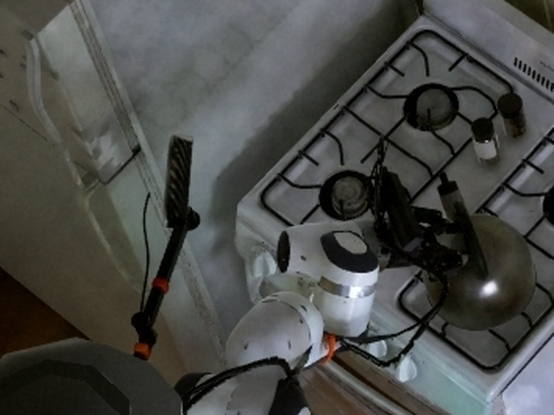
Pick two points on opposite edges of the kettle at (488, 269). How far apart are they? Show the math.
True size ~ 19.7 cm
Opposite edges: (484, 330), (493, 215)
Apparent size = sqrt((493 - 484)**2 + (330 - 215)**2) = 115 px
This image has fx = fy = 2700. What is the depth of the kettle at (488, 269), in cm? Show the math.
Depth = focal length * true size / apparent size = 2700 * 19.7 / 115 = 462.5 cm
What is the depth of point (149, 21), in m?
4.377
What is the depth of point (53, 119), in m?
4.474
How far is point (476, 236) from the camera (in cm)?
442.5
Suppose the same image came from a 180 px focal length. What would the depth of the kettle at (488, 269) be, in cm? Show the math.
Depth = focal length * true size / apparent size = 180 * 19.7 / 115 = 30.8 cm
